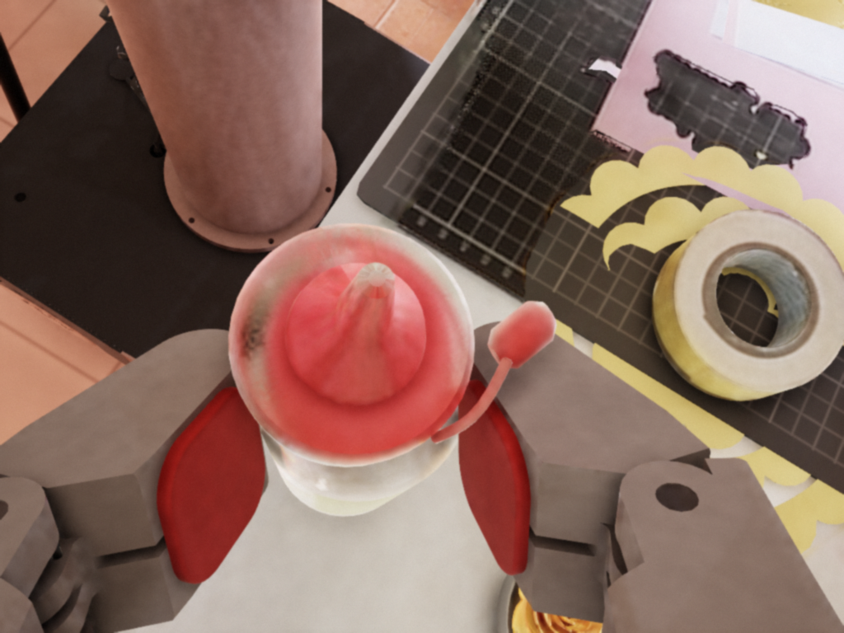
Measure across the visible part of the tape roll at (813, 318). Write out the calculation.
Actual size ≈ 7.5 cm
Opposite edges: (747, 209), (747, 400)
Size in pixels = 400 − 209 = 191 px
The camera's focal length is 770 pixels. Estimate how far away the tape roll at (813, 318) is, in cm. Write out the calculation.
Depth = focal length × actual size ÷ size in pixels = 770 × 7.5 ÷ 191 = 30.2 cm
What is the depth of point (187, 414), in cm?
13.3
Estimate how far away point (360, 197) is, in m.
0.314
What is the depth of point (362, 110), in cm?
91.4
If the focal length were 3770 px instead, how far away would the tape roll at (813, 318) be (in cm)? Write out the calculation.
Depth = focal length × actual size ÷ size in pixels = 3770 × 7.5 ÷ 191 = 148.0 cm
